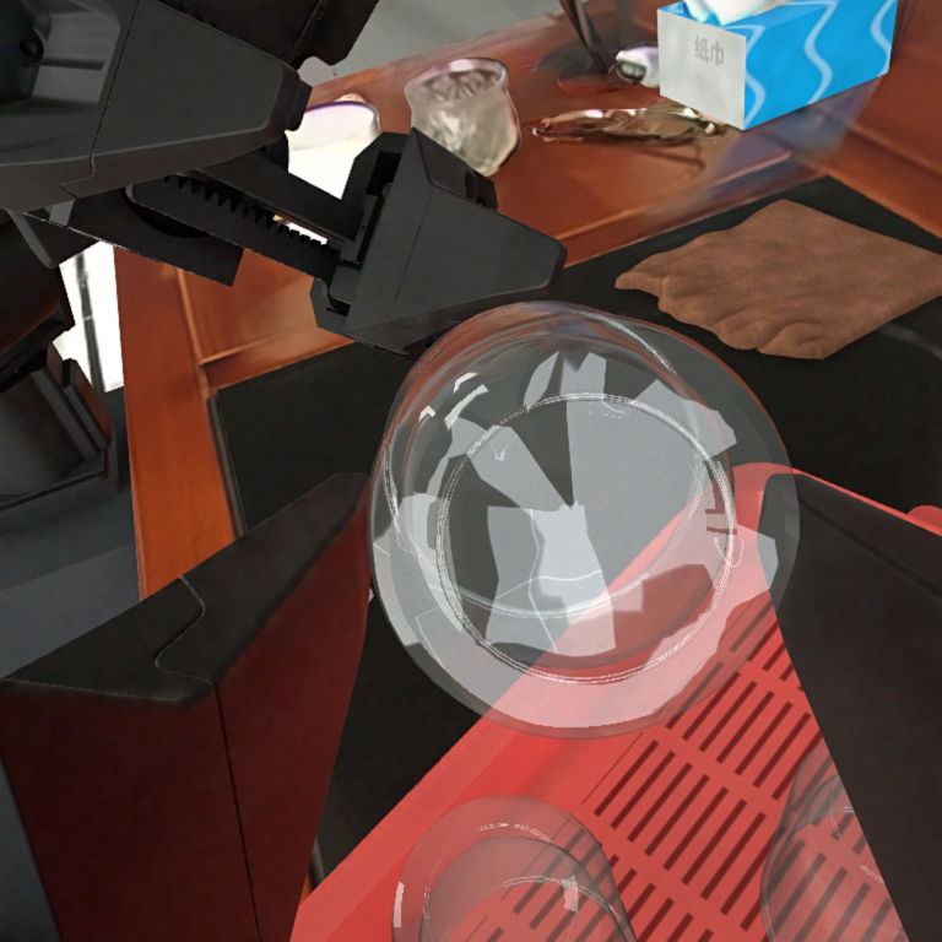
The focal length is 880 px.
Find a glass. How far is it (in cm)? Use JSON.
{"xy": [548, 588], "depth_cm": 9.5}
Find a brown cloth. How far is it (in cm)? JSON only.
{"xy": [752, 268], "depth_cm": 48.3}
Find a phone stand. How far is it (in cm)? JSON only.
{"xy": [595, 71], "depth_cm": 72.4}
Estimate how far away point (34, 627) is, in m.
0.433
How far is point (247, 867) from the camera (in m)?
0.070
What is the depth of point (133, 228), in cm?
22.3
